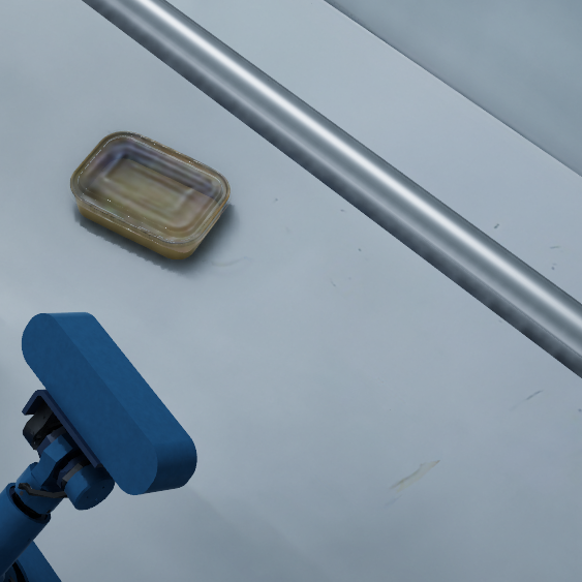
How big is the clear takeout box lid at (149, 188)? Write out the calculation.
True span ~ 16.9 cm
Endpoints: (84, 157), (216, 221)
Span in the image = sqrt((216 - 84)**2 + (221 - 157)**2) = 147 px
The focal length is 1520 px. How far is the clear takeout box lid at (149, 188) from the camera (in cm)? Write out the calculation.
Distance from the camera = focal length * true span / span in the image = 1520 * 16.9 / 147 = 174.7 cm
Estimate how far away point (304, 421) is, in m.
1.536
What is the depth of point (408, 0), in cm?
183.4
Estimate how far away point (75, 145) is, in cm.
176.7
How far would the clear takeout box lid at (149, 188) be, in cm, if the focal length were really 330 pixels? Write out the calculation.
Distance from the camera = focal length * true span / span in the image = 330 * 16.9 / 147 = 37.9 cm
